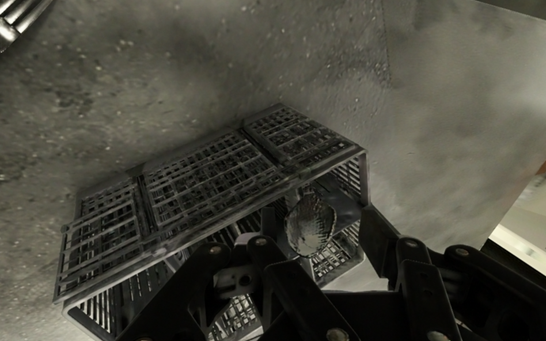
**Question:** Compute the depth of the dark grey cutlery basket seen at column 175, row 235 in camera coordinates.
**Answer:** 17.7 centimeters

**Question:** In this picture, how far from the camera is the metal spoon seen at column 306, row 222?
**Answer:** 19.1 centimeters

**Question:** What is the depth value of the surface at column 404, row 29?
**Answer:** 32.9 centimeters

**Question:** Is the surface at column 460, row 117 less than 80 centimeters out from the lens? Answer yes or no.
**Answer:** yes

